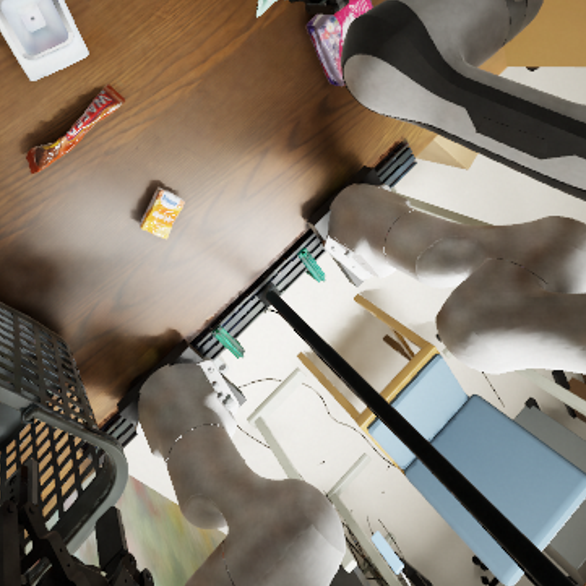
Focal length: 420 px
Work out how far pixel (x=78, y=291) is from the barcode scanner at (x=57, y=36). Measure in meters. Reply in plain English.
Roughly 0.415 metres.

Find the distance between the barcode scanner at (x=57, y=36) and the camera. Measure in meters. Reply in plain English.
The camera is 0.440 metres from the barcode scanner at (x=57, y=36).

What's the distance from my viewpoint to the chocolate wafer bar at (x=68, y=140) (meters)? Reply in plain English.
It's 0.525 metres away.

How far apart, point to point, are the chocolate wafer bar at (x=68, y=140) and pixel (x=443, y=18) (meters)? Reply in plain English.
Around 0.498 metres, point to point.

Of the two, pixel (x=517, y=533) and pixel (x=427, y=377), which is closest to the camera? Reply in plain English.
Pixel (x=517, y=533), by the look of it.

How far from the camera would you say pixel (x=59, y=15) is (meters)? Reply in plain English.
About 0.415 metres from the camera.

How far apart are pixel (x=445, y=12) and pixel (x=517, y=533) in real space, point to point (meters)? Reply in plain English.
Around 0.504 metres.

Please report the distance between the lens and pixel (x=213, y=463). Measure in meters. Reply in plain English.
Maybe 0.665 metres.

